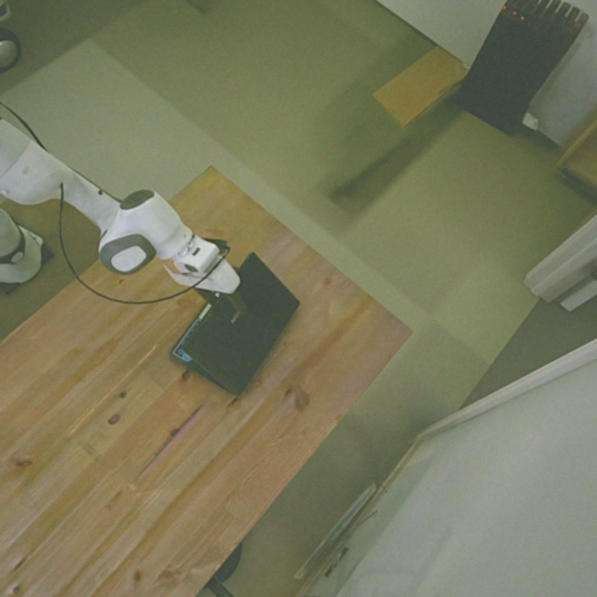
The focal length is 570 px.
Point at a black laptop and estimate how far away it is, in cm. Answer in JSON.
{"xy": [235, 339], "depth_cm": 134.5}
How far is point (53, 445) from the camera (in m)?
1.297
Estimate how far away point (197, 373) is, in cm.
139.9
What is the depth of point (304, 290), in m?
1.520
